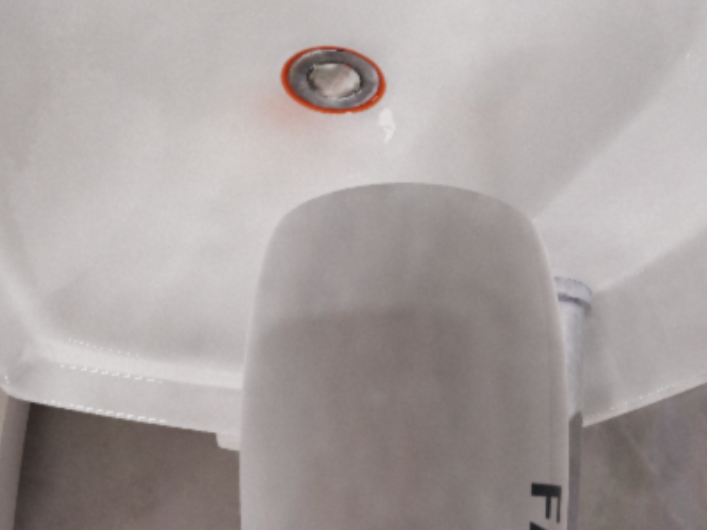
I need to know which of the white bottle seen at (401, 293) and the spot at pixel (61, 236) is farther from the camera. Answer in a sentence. It's the spot at pixel (61, 236).
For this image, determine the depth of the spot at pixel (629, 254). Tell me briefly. Close to 34.7 cm.
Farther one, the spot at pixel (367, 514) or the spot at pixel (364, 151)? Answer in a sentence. The farther one is the spot at pixel (364, 151).
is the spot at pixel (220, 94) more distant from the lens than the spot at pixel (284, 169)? Nope.
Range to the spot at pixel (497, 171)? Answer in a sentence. The spot at pixel (497, 171) sits about 36.4 cm away.
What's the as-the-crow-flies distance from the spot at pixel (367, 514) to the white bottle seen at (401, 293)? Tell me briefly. Straight line: 2.3 cm.
